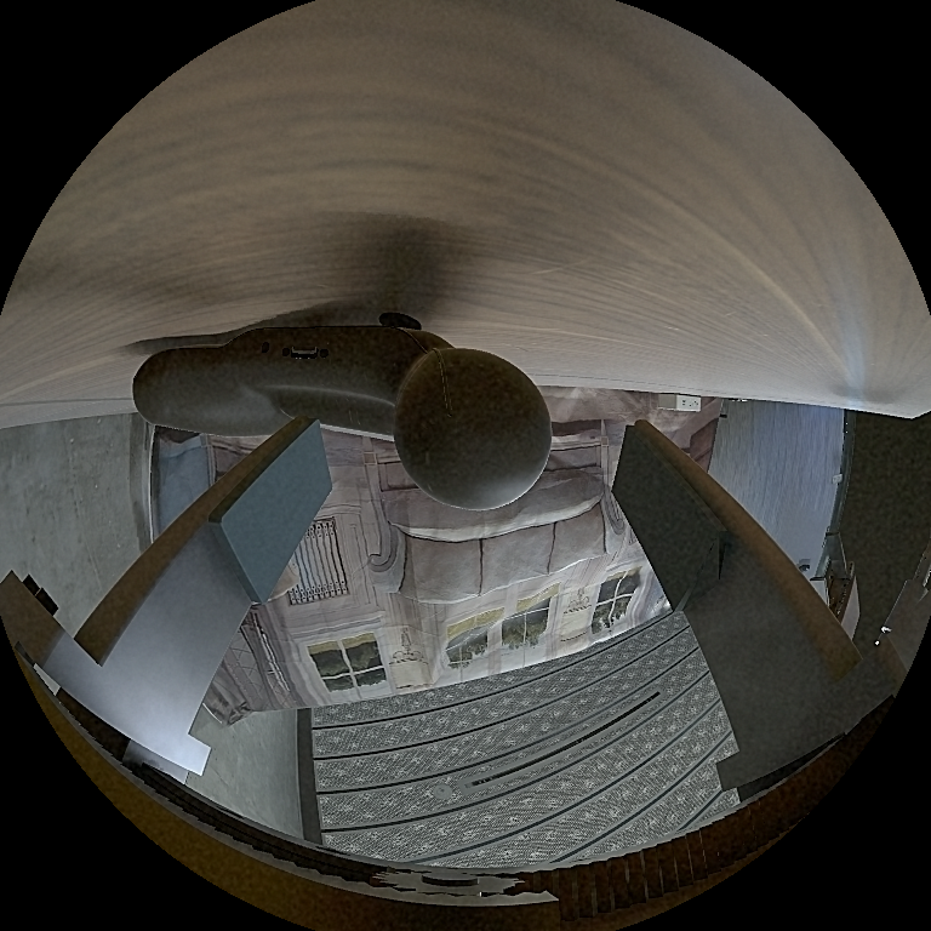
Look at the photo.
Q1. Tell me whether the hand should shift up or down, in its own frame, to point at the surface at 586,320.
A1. up

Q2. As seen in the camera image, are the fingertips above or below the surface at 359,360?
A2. below

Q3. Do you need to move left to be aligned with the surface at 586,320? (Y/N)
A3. N

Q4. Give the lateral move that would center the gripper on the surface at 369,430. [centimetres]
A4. 3.8 left

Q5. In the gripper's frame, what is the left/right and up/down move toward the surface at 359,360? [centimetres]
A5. 3.4 left and 2.0 up

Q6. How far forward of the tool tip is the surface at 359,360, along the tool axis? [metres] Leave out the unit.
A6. 0.021

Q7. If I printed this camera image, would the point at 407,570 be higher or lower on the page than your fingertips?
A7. lower

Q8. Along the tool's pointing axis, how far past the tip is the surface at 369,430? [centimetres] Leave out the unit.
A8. 3.7

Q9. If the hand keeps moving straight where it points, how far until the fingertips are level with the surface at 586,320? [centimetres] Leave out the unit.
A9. 6.7

